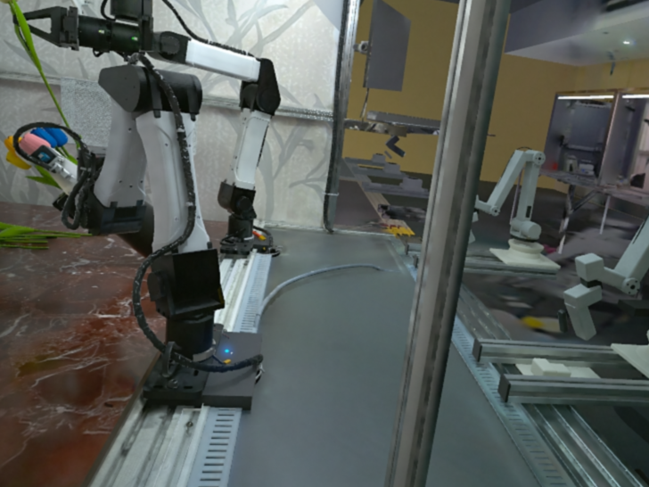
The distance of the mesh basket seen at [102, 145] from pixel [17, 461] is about 105.8 cm.
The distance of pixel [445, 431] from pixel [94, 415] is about 43.1 cm.
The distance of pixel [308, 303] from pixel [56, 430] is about 51.2 cm.
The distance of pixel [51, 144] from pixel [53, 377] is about 48.3 cm.
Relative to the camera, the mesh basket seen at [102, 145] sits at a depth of 144.1 cm.
